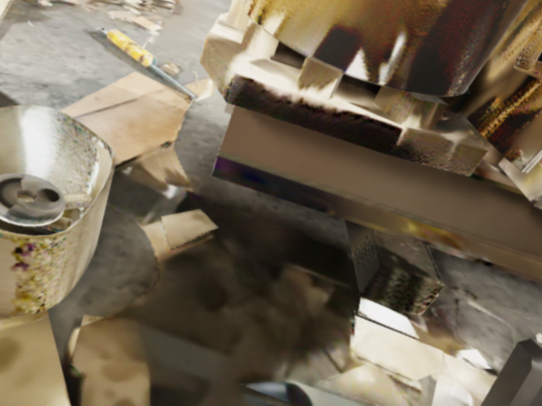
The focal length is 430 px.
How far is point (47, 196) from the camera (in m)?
0.29
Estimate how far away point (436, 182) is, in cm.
38.7
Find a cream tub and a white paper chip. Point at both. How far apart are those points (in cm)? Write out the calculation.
Cream tub: at (24, 268), depth ≈ 23.3 cm
White paper chip: at (402, 321), depth ≈ 34.9 cm
Offset in the image plane ≈ 26.4 cm
Depth offset = 34.9 − 23.3 = 11.6 cm
Distance = √(offset in the image plane² + depth offset²) = √(26.4² + 11.6²) = 28.8 cm
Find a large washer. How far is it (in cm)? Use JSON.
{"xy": [27, 214], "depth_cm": 26.9}
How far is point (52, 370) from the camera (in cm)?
24.4
